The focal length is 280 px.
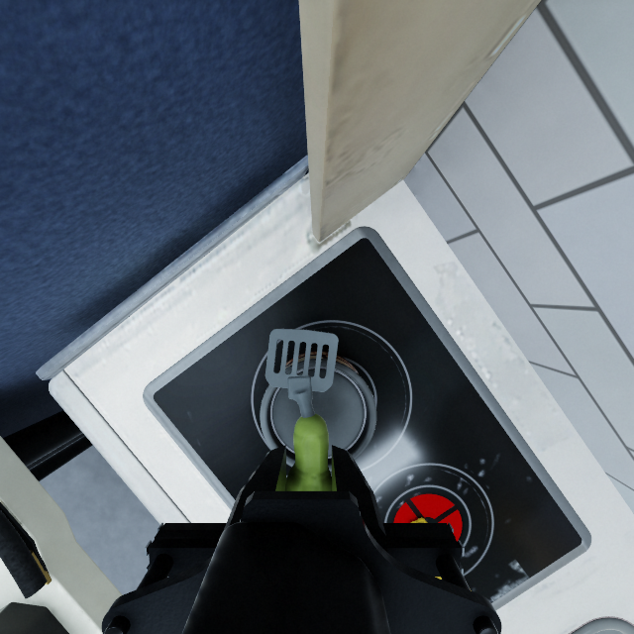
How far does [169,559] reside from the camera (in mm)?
90

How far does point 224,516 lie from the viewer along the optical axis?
20.5 cm

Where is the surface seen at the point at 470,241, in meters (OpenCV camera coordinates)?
(0.089, -0.044, 0.166)

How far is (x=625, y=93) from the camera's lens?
0.07m

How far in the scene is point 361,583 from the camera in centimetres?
6.4

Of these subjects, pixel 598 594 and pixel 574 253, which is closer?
pixel 574 253

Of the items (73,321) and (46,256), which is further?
(73,321)

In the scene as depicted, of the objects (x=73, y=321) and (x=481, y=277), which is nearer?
(x=481, y=277)

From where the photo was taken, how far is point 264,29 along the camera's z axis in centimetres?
11.2

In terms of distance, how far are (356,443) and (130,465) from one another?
162mm

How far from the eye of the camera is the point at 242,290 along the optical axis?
192mm

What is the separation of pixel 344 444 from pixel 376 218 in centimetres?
14.4

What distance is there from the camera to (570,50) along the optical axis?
7.4 cm

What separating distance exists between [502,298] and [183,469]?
9.54 inches

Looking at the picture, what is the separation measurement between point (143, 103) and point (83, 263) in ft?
0.35

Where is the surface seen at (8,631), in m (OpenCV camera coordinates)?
(-0.210, 0.214, 0.193)

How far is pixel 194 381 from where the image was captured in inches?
7.71
